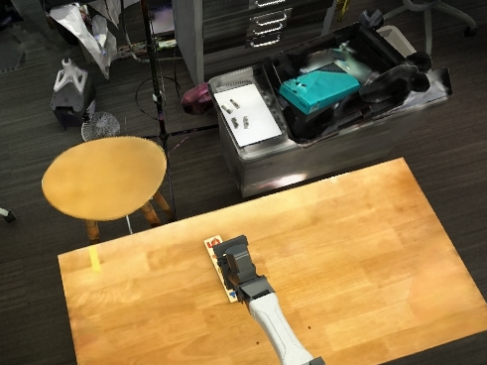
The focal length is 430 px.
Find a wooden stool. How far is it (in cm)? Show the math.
Pixel: (133, 176)
Opposite edges: (50, 203), (165, 171)
Size in the image = √((165 − 50)² + (203 − 171)²) = 119 px
True size ≈ 38.4 cm
Distance from the camera = focal length × true size / size in the image = 430 × 38.4 / 119 = 138.8 cm
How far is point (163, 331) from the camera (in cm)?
127.9
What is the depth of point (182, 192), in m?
2.338
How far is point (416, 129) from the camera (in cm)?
242.7
